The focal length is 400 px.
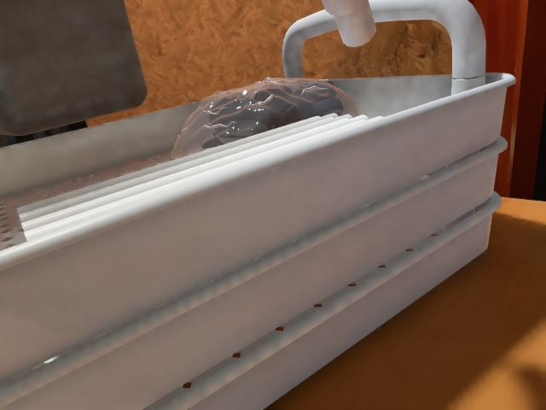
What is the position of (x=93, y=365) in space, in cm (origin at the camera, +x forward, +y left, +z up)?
(14.2, 6.4, -5.7)

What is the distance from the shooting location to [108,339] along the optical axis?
140 mm

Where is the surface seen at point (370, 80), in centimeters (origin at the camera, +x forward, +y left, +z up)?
(37.4, -9.1, 11.6)

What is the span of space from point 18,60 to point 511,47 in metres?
0.483

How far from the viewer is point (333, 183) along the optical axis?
0.638ft

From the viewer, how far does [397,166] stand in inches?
8.59

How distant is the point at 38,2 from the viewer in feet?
1.248

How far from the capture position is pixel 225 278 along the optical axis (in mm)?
165

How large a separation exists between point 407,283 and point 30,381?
0.652 feet

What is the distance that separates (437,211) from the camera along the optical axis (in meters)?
0.249

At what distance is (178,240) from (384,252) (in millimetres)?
125

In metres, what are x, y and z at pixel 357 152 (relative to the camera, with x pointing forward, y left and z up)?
(0.201, -0.043, 0.026)

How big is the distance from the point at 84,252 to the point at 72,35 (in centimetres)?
36.0

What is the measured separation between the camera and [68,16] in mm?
402

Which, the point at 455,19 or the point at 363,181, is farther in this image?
the point at 455,19

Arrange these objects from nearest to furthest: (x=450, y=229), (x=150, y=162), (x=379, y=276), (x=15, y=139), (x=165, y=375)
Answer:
(x=165, y=375), (x=379, y=276), (x=450, y=229), (x=150, y=162), (x=15, y=139)

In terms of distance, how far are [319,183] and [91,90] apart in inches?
13.44

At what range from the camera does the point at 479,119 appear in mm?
251

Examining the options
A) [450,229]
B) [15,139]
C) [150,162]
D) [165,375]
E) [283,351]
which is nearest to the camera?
[165,375]

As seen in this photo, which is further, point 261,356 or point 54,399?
point 261,356

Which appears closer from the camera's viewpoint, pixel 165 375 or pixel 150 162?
pixel 165 375

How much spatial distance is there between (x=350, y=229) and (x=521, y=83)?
1.055 ft

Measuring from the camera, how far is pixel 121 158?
39.0cm
